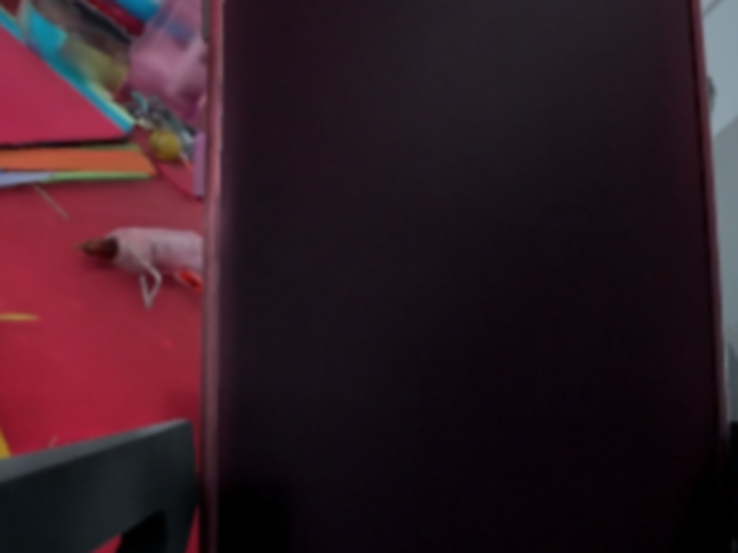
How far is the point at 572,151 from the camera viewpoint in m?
0.090

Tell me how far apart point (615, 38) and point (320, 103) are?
1.90 inches

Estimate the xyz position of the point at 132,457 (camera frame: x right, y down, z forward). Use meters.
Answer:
(-0.027, 0.020, 0.061)

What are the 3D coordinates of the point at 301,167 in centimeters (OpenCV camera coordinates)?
(-1.1, -1.7, 8.8)

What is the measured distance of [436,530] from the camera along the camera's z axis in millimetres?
82

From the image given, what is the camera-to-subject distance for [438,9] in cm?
9.2

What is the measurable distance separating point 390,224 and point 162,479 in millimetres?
49

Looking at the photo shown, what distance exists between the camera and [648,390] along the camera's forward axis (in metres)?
0.086

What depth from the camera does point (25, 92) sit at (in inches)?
15.70

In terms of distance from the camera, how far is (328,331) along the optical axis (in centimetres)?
8.5

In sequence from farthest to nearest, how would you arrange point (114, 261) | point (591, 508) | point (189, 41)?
1. point (189, 41)
2. point (114, 261)
3. point (591, 508)

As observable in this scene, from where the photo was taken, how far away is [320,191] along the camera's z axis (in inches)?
3.45

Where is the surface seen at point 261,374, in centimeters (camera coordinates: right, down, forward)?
(-1.6, 1.5, 8.4)

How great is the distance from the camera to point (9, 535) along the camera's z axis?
0.132 ft

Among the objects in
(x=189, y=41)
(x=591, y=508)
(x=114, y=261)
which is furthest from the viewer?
(x=189, y=41)

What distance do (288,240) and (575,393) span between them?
0.050 meters

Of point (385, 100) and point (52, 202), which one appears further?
point (52, 202)

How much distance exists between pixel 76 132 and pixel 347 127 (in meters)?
0.387

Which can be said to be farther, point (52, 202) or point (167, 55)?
point (167, 55)

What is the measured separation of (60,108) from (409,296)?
16.75 inches

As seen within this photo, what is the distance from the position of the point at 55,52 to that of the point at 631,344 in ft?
1.690

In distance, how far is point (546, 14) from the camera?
0.304ft

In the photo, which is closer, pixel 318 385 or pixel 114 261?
pixel 318 385
